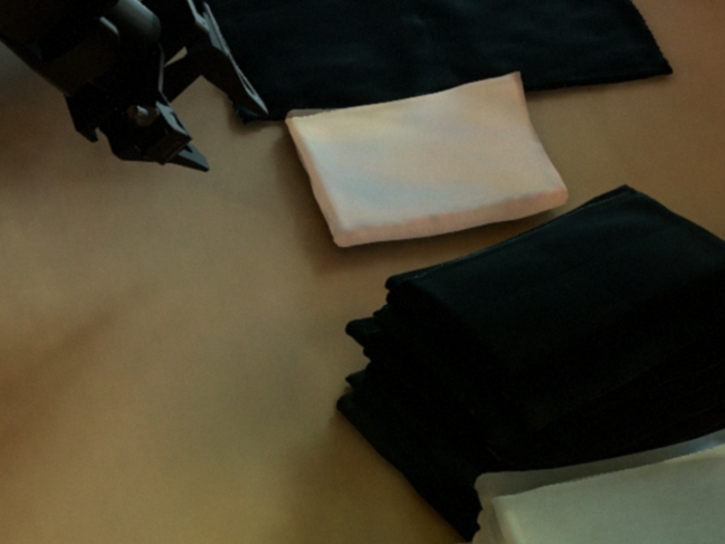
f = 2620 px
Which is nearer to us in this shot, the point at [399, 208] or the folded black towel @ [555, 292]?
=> the folded black towel @ [555, 292]
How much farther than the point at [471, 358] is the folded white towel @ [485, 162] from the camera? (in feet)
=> 0.9 ft
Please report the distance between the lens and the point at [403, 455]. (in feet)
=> 4.9 ft
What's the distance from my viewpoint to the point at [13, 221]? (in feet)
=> 5.6 ft
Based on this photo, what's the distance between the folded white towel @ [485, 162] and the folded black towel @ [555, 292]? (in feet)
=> 0.9 ft
